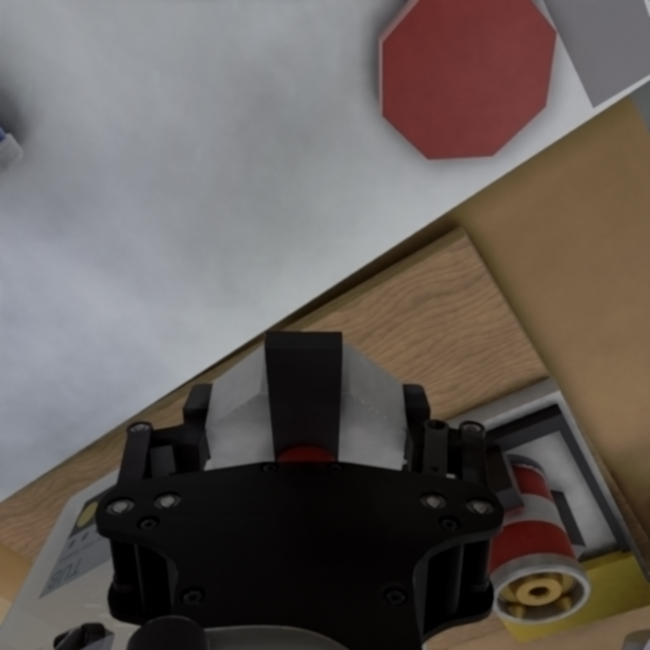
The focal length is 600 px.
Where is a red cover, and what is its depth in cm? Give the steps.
Location: (445, 103)
Endpoints: (379, 79), (549, 79)
Apparent size = 549 − 379 = 170 px
True size ≈ 6.0 cm
Distance = focal length × true size ÷ apparent size = 600 × 6.0 ÷ 170 = 21.2 cm
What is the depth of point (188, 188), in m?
0.25
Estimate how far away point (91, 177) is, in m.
0.25
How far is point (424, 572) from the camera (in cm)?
12.0
